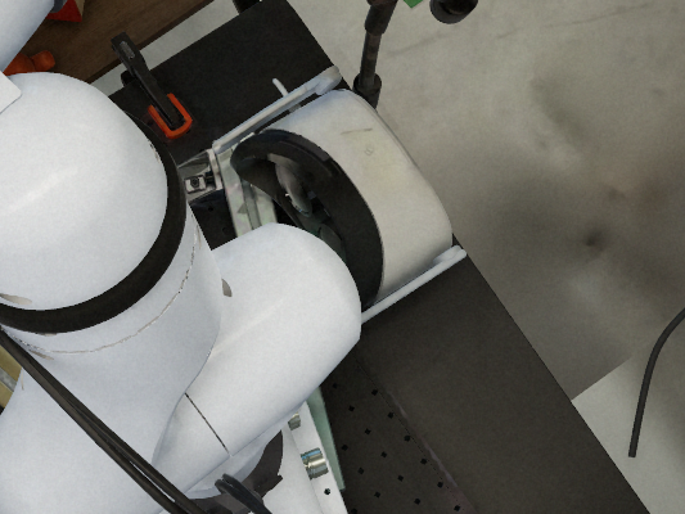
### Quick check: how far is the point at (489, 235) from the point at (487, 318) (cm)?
78 centimetres

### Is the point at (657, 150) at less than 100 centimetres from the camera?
no

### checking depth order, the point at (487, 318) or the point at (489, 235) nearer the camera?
the point at (487, 318)

